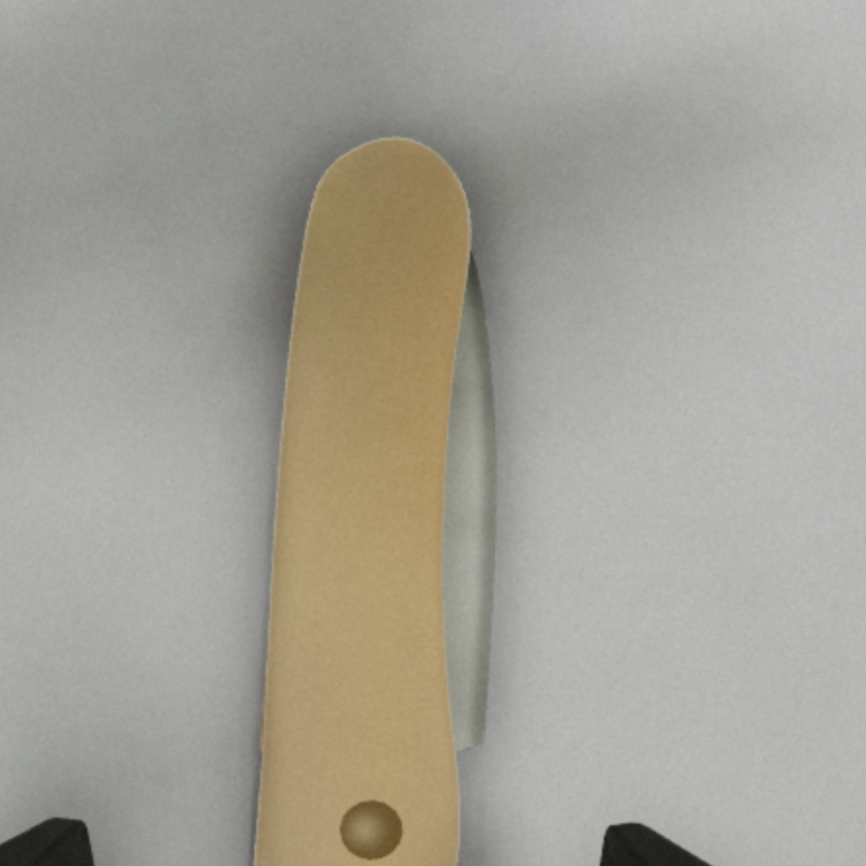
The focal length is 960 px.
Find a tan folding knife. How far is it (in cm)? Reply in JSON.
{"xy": [333, 847], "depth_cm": 9.2}
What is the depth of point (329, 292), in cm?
12.1
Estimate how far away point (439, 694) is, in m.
0.100
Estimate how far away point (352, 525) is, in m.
0.108
